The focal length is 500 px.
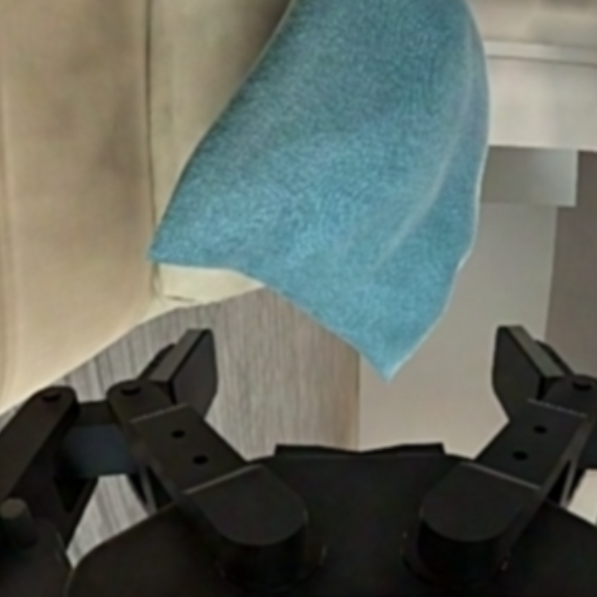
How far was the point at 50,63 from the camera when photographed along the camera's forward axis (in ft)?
0.808

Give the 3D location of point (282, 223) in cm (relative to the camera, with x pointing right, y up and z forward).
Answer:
(-1.0, 4.6, 30.4)

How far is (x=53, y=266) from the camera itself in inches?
10.94

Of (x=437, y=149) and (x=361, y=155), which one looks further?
(x=437, y=149)

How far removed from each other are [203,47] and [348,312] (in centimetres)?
26.8

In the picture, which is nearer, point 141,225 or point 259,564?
point 259,564

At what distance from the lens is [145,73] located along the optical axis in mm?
378

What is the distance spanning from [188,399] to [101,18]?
28.8cm

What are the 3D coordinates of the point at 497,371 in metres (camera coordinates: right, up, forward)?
(0.059, -0.023, 0.140)

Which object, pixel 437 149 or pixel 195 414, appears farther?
pixel 437 149

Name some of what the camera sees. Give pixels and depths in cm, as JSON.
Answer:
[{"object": "blue cushion", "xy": [292, 206], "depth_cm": 29.8}]

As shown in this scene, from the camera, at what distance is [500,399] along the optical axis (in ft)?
0.447

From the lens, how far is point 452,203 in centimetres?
45.1

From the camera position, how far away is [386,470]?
80 mm

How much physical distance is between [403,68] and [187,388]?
276 millimetres

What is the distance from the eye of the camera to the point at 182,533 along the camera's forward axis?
0.067m

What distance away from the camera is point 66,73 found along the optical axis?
10.30 inches

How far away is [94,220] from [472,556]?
31.2 cm
